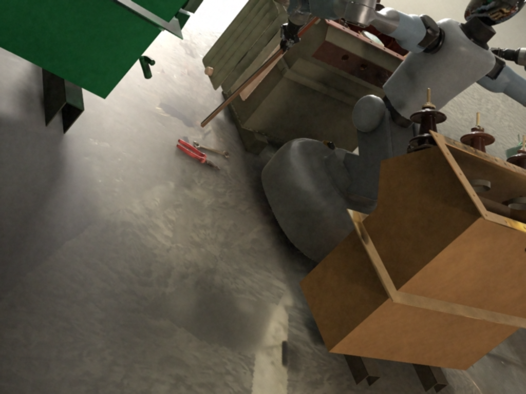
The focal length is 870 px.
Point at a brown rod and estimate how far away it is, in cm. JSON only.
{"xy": [260, 70], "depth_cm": 338.3}
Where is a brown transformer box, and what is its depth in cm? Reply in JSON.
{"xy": [435, 257], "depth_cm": 269.5}
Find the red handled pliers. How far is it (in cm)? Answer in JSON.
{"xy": [202, 160], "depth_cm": 337.4}
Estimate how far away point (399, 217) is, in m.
2.835
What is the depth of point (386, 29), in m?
2.891
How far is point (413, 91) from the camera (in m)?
3.196
